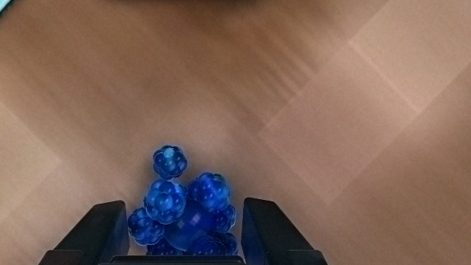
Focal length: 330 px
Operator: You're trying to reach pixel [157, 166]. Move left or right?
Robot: left
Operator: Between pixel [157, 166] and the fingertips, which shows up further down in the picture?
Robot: the fingertips
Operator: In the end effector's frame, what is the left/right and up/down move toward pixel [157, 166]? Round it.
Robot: 1 cm left and 2 cm up
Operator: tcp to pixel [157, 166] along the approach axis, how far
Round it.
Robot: 2 cm
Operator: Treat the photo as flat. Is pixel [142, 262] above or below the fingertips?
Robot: below
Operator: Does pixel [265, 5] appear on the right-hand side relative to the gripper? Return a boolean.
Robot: true
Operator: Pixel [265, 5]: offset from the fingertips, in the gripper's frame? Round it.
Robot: 4 cm right, 8 cm up and 7 cm forward
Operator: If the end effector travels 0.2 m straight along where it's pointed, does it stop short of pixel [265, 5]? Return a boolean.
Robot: false
